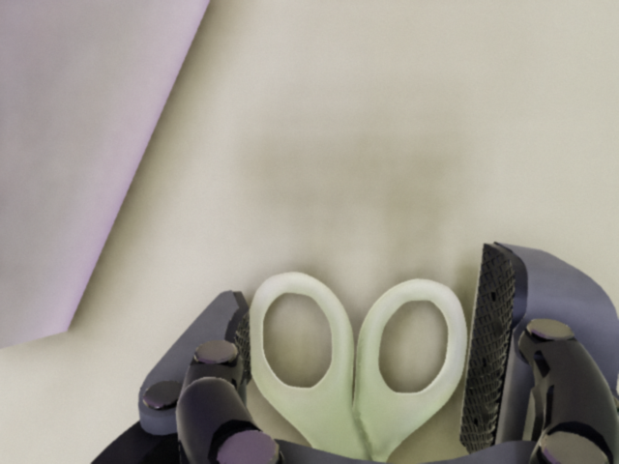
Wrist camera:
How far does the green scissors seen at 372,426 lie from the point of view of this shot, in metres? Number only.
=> 0.142
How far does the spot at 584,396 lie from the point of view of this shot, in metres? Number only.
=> 0.075
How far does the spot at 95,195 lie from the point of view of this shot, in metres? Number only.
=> 0.144
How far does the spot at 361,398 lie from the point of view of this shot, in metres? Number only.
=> 0.143
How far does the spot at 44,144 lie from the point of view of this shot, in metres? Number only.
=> 0.111
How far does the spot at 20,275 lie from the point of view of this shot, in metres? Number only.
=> 0.123
